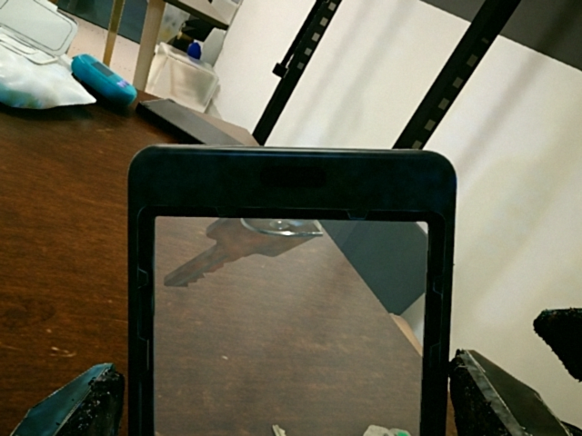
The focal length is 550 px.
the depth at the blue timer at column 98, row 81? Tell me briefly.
Estimated at 59.0 centimeters.
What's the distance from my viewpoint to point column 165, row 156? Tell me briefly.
Point column 165, row 156 sits about 10.8 centimeters away.
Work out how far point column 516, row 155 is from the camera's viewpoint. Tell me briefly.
It's roughly 141.7 centimeters from the lens.
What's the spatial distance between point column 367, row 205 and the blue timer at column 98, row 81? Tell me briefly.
I get 55.0 centimeters.
